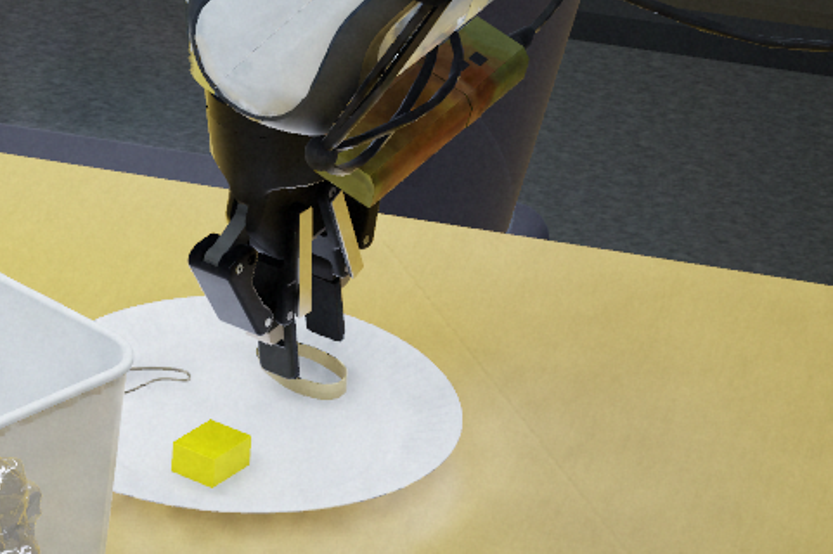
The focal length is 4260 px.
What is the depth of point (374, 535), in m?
2.08
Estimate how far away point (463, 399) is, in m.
2.21
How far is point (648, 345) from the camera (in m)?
2.28
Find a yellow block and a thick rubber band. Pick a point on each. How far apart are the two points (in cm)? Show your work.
Yellow block: at (206, 464), depth ≈ 210.6 cm
Thick rubber band: at (340, 369), depth ≈ 220.6 cm
Gap in the image plane ≈ 8.1 cm
Depth gap = 220.6 - 210.6 = 10.0 cm
Straight-line distance = sqrt(gap in the image plane^2 + depth gap^2) = sqrt(8.1^2 + 10.0^2) = 12.9 cm
